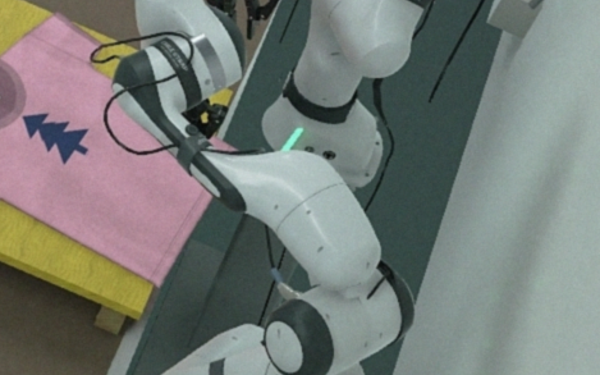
In this image, the depth of the board @ 17,231 is roughly 10.5 ft.
In this image, the depth of point 31,31 is roughly 11.2 ft.
In this image, the depth of point 12,312 is roughly 10.6 ft.
In this image, the depth of point 91,330 is roughly 10.7 ft.
In this image, the depth of point 108,41 is roughly 11.4 ft.
In this image, the depth of point 91,85 is roughly 11.2 ft.
